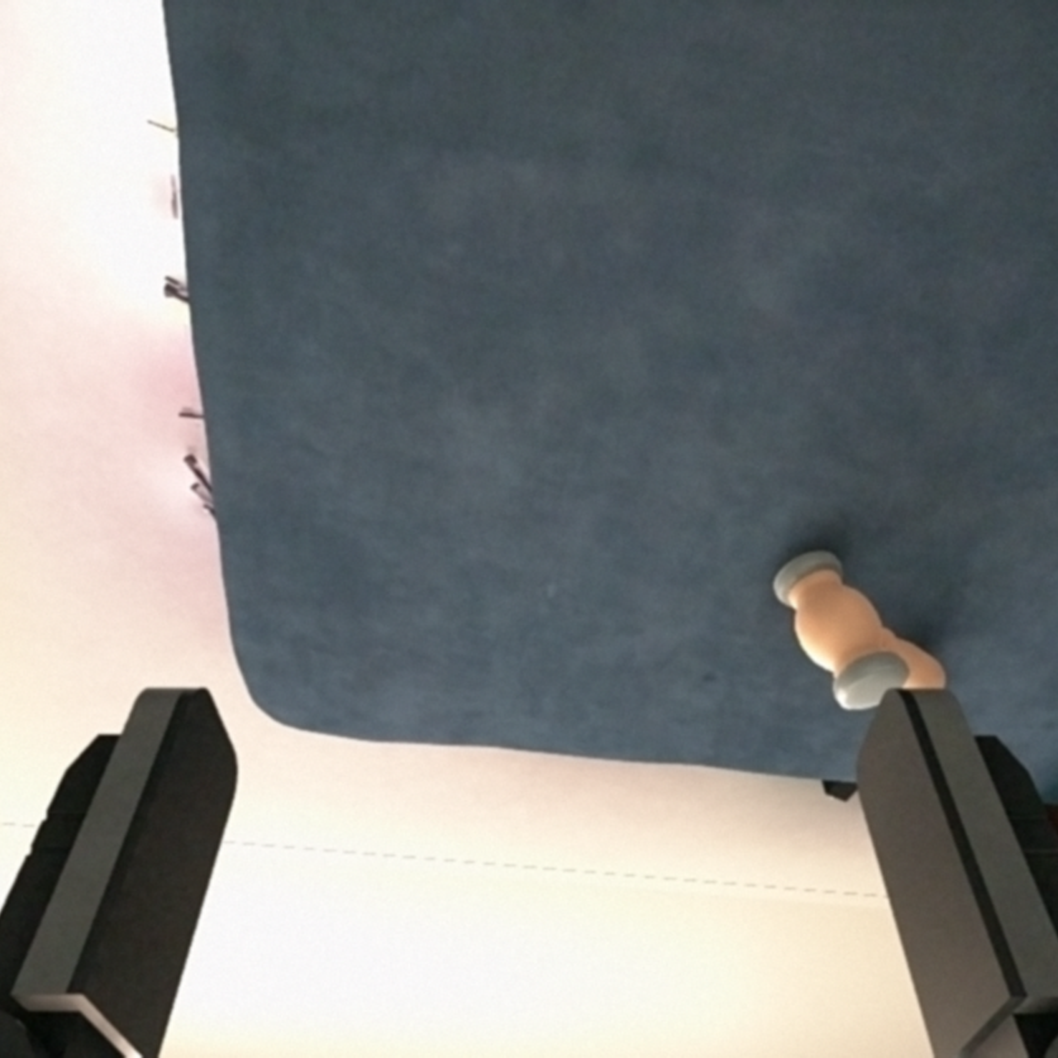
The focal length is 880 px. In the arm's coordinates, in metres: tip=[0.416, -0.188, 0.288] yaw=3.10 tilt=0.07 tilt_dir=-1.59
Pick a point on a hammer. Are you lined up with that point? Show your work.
Hammer: pixel (842, 629)
Spot straight below the gripper: (548, 162)
Gap right in the image ≈ 0.129 m
Gap up in the image ≈ -0.180 m
Image right, in the arm's axes = (cos(yaw), sin(yaw)) = (cos(3.10), sin(3.10)) = (-0.999, 0.042)
Image up, in the arm's axes = (-sin(yaw), cos(yaw)) = (-0.042, -0.999)
Move = gap right × image right + gap up × image up = 0.129 × (-0.999, 0.042) + (-0.180) × (-0.042, -0.999) = (-0.121, 0.185) m
Goal = tip + move = (0.416, -0.188) + (-0.121, 0.185) = (0.295, -0.003) m
Distance to move = √((-0.121)² + 0.185²) = 0.221 m
Lined up (within 0.02 m)? 0.221 ≥ 0.02, so no
